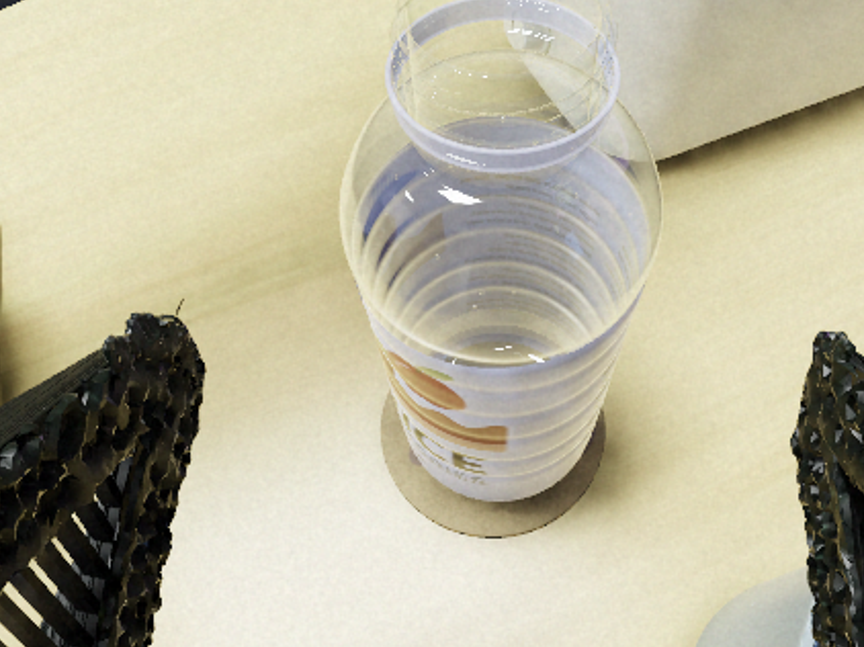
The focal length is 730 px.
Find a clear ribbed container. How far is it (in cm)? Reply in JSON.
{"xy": [516, 250], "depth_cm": 13.4}
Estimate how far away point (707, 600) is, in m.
0.252
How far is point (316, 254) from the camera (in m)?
0.336
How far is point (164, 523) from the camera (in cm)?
9.3
